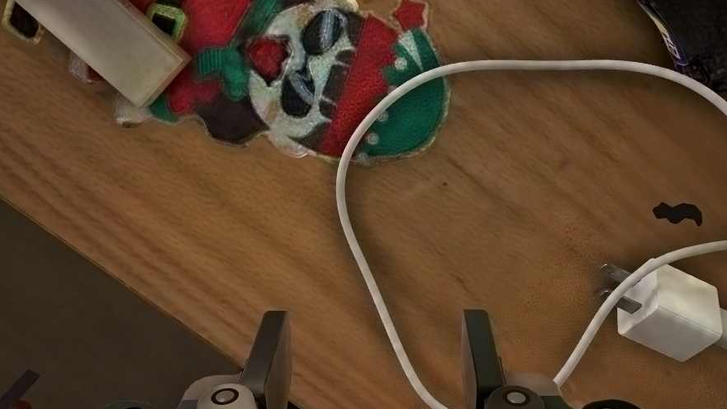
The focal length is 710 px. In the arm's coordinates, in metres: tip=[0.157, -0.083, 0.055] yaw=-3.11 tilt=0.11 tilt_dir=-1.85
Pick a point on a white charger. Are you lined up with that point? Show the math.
White charger: pixel (685, 321)
Where the gripper would land: (376, 236)
Gap right in the picture: about 0.114 m
Gap up in the picture: about -0.023 m
Picture right, in the arm's axes = (cos(yaw), sin(yaw)) = (cos(-3.11), sin(-3.11)) = (-1.000, -0.032)
Picture up, in the arm's axes = (-sin(yaw), cos(yaw)) = (0.032, -1.000)
Move = gap right * picture right + gap up * picture up = 0.114 * (-1.000, -0.032) + (-0.023) * (0.032, -1.000) = (-0.115, 0.019) m
New position = tip + move = (0.157, -0.083) + (-0.115, 0.019) = (0.042, -0.064) m
Distance to move = sqrt((-0.115)^2 + 0.019^2) = 0.117 m
Lined up (within 0.02 m)? 0.117 >= 0.02, so no
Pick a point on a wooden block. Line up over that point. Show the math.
Wooden block: pixel (105, 24)
Where the gripper would land: (376, 236)
Gap right in the picture: about -0.096 m
Gap up in the picture: about 0.085 m
Picture right, in the arm's axes = (cos(yaw), sin(yaw)) = (cos(-3.11), sin(-3.11)) = (-1.000, -0.032)
Picture up, in the arm's axes = (-sin(yaw), cos(yaw)) = (0.032, -1.000)
Move = gap right * picture right + gap up * picture up = -0.096 * (-1.000, -0.032) + 0.085 * (0.032, -1.000) = (0.099, -0.082) m
New position = tip + move = (0.157, -0.083) + (0.099, -0.082) = (0.256, -0.165) m
Distance to move = sqrt(0.099^2 + (-0.082)^2) = 0.129 m
Already lined up (within 0.02 m)? 0.129 >= 0.02, so no
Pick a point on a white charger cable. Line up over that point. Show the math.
White charger cable: pixel (582, 64)
Where the gripper would land: (376, 236)
Gap right in the picture: about 0.080 m
Gap up in the picture: about 0.070 m
Picture right, in the arm's axes = (cos(yaw), sin(yaw)) = (cos(-3.11), sin(-3.11)) = (-1.000, -0.032)
Picture up, in the arm's axes = (-sin(yaw), cos(yaw)) = (0.032, -1.000)
Move = gap right * picture right + gap up * picture up = 0.080 * (-1.000, -0.032) + 0.070 * (0.032, -1.000) = (-0.078, -0.073) m
New position = tip + move = (0.157, -0.083) + (-0.078, -0.073) = (0.079, -0.156) m
Distance to move = sqrt((-0.078)^2 + (-0.073)^2) = 0.107 m
Already lined up (within 0.02 m)? 0.107 >= 0.02, so no
